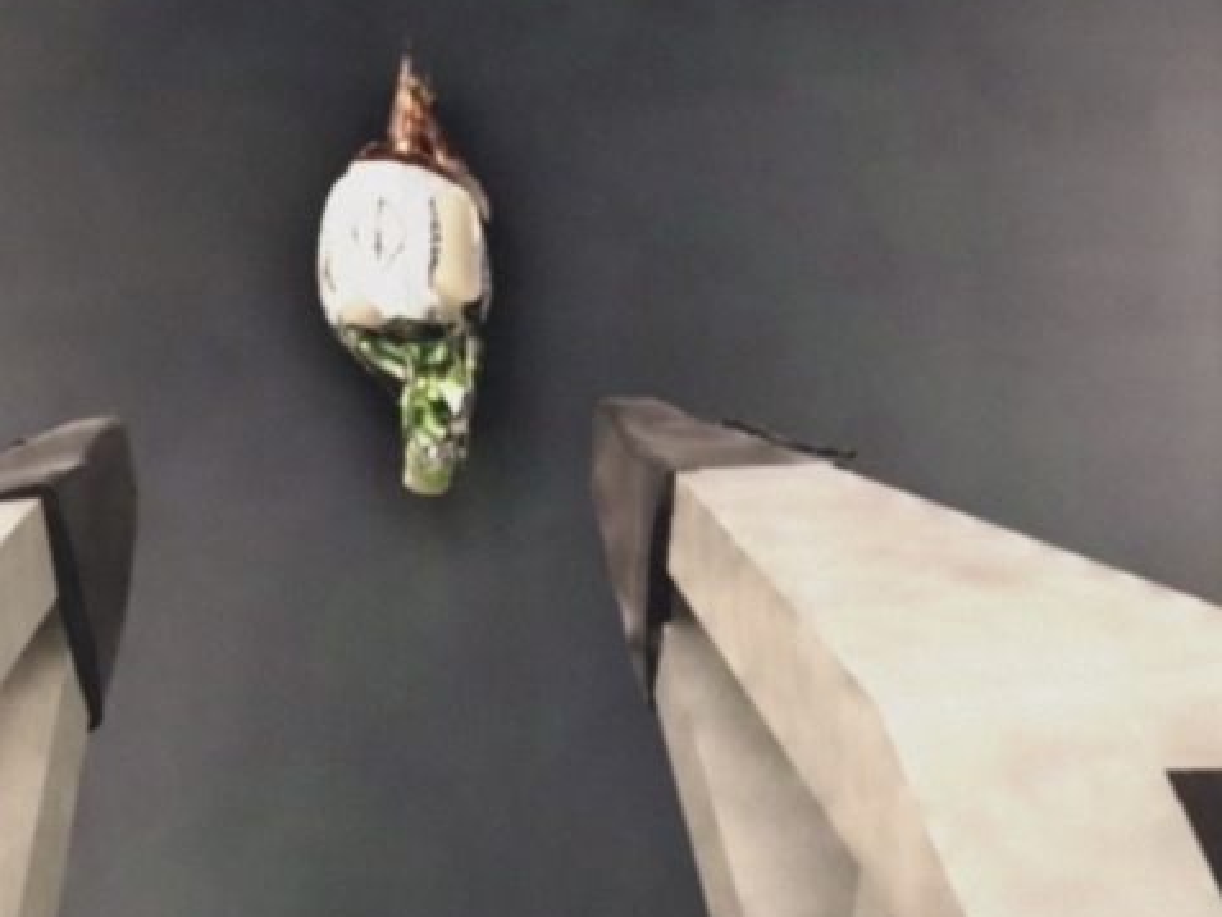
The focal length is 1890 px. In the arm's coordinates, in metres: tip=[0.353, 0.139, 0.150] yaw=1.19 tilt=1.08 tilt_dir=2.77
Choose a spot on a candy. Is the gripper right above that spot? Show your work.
Candy: at (423, 160)
Where the gripper would land: (393, 767)
Gap right in the image ≈ 0.007 m
Gap up in the image ≈ 0.076 m
Image right, in the arm's axes = (cos(yaw), sin(yaw)) = (cos(1.19), sin(1.19)) = (0.372, 0.928)
Image up, in the arm's axes = (-sin(yaw), cos(yaw)) = (-0.928, 0.372)
Move = gap right × image right + gap up × image up = 0.007 × (0.372, 0.928) + 0.076 × (-0.928, 0.372) = (-0.068, 0.035) m
Target = tip + move = (0.353, 0.139) + (-0.068, 0.035) = (0.285, 0.174) m
Distance to move = √((-0.068)² + 0.035²) = 0.076 m
Lined up (within 0.02 m)? 0.076 ≥ 0.02, so no
